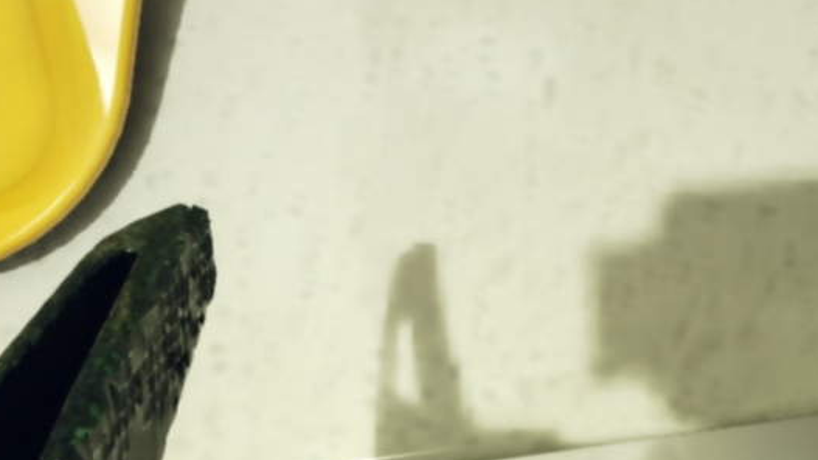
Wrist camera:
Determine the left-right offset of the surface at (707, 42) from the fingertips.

1.0 in right

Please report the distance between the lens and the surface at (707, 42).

8.9 in

